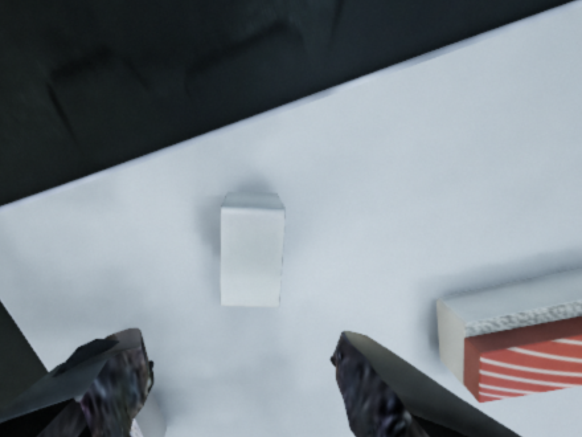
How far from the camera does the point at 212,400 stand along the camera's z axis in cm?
15.9

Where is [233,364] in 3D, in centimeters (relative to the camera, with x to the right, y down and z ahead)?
(-3.1, 7.7, 15.5)

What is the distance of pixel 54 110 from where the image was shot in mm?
121

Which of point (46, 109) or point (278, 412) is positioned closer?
point (46, 109)

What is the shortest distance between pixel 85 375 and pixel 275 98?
11.6cm

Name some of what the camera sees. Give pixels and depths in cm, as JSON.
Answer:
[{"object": "white block", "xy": [262, 253], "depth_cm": 10.1}]

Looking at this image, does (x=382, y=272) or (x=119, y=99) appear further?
(x=382, y=272)

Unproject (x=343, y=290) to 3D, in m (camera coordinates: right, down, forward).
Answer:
(0.023, 0.035, 0.152)

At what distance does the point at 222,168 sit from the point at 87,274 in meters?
0.081

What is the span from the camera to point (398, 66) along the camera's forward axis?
13.1 centimetres

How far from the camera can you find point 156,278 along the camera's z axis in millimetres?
138

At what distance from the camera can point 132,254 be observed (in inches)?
5.26

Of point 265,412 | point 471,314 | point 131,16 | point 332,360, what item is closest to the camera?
point 332,360

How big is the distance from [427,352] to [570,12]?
148 mm

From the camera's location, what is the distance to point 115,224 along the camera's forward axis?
0.425 ft

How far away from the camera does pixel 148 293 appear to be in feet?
0.456

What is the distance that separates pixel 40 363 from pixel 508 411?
25.9cm

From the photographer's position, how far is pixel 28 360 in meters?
0.145
